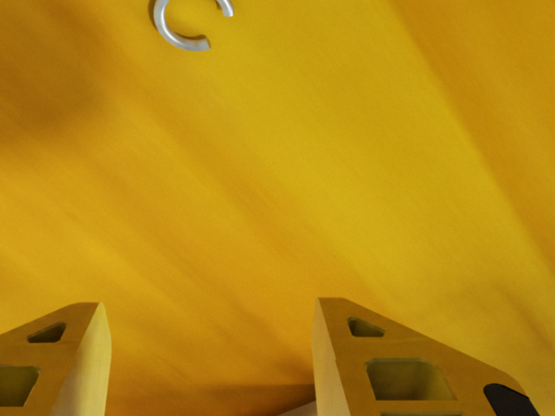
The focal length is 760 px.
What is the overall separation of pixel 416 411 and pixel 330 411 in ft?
0.07

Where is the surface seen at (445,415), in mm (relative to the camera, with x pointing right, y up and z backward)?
(22, -28, -101)

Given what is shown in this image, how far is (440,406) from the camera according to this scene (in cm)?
10.3

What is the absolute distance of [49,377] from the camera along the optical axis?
0.11 metres

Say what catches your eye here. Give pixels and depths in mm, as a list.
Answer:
- small silver open ring (164, 28): 183 mm

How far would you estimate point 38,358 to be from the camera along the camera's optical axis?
0.11m

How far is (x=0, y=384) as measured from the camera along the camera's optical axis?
113 millimetres

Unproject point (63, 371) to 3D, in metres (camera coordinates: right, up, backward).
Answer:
(-0.031, -0.024, -0.109)

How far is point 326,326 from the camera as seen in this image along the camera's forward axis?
12.1 centimetres

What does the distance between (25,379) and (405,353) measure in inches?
2.26

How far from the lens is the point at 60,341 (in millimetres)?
117

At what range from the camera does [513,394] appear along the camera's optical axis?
0.11 metres

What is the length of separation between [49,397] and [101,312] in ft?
0.09

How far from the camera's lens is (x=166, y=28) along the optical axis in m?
0.18
